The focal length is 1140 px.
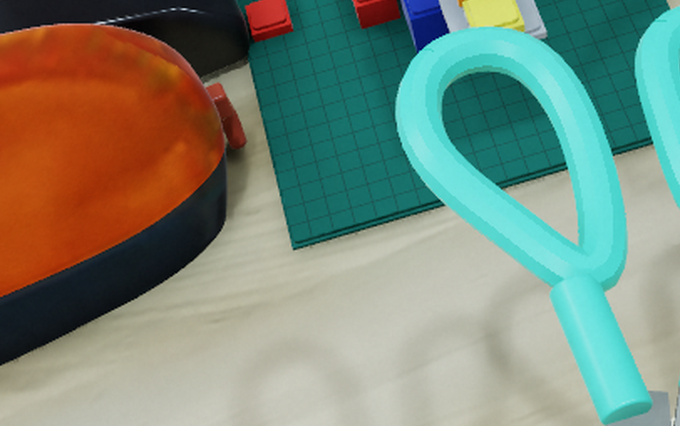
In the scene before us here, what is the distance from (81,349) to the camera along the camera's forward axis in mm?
408

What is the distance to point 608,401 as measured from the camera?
0.20 meters

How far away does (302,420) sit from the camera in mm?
377

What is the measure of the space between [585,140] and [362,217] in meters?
0.18

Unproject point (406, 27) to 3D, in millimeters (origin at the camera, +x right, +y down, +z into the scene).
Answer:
(26, -72, 451)

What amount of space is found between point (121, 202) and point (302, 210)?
0.07m

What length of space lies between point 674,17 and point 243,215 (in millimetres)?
213

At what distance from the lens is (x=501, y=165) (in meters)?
0.41

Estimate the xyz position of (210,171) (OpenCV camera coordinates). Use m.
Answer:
(-0.045, -0.014, 0.402)

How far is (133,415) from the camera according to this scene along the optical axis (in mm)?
391

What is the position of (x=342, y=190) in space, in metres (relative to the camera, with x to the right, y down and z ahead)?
(0.001, -0.008, 0.416)

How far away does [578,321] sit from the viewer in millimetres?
208

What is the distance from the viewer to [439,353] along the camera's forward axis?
0.38 meters

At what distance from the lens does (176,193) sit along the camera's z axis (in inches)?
15.55

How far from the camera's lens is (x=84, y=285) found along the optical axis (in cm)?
39.5

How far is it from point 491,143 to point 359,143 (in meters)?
0.05
